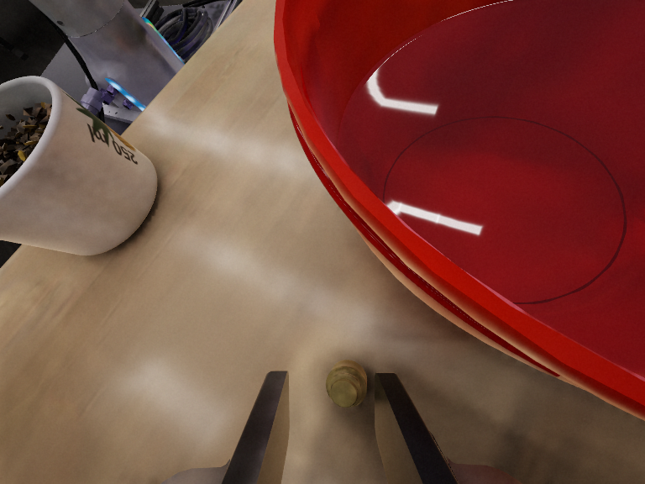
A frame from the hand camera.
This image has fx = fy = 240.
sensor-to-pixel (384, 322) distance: 10 centimeters
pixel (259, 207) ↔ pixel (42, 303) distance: 15 centimeters
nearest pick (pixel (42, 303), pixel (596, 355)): pixel (596, 355)
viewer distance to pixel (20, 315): 14 centimeters
